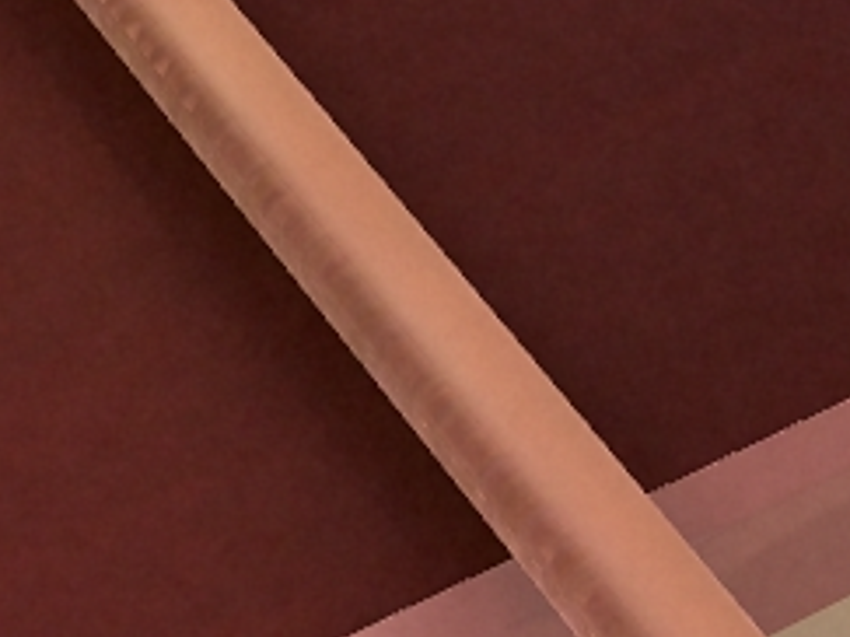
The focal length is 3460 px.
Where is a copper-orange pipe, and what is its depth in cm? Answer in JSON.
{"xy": [320, 222], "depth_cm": 40.4}
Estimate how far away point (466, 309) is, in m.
0.393
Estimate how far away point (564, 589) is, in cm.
36.8
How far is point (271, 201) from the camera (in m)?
0.410
